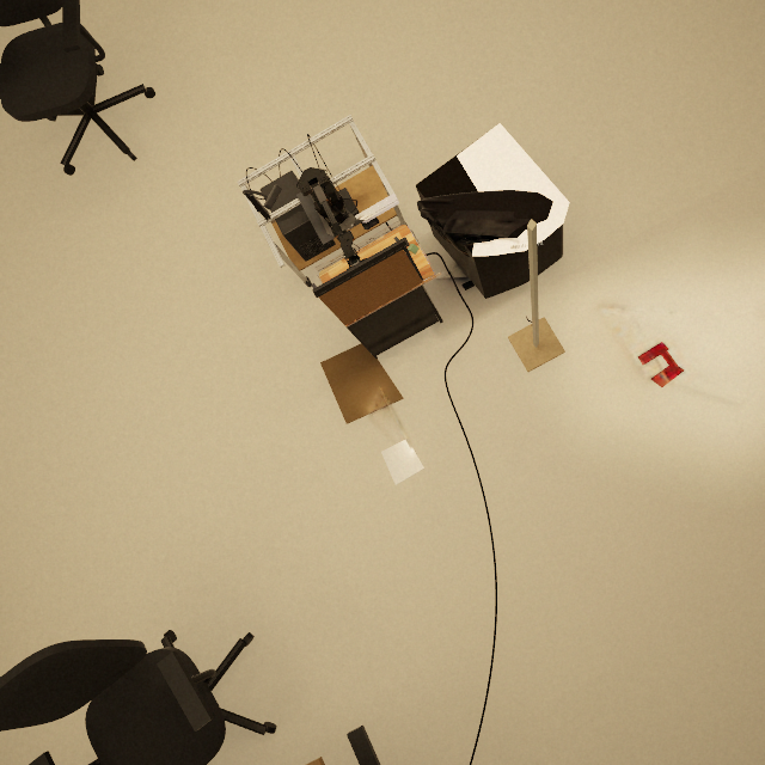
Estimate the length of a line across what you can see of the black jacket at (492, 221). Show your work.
Real size ≈ 45.8 cm
Endpoints: (432, 228), (548, 215)
Size in pixels = √((548 - 432)² + (228 - 215)²) = 117 px
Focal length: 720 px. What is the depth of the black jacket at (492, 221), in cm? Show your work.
Distance = focal length × real size / size in pixels = 720 × 45.8 / 117 = 281.8 cm
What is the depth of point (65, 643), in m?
2.20
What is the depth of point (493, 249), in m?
2.73
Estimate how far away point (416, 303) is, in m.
2.87
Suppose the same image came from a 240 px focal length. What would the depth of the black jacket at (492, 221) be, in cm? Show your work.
Distance = focal length × real size / size in pixels = 240 × 45.8 / 117 = 93.9 cm
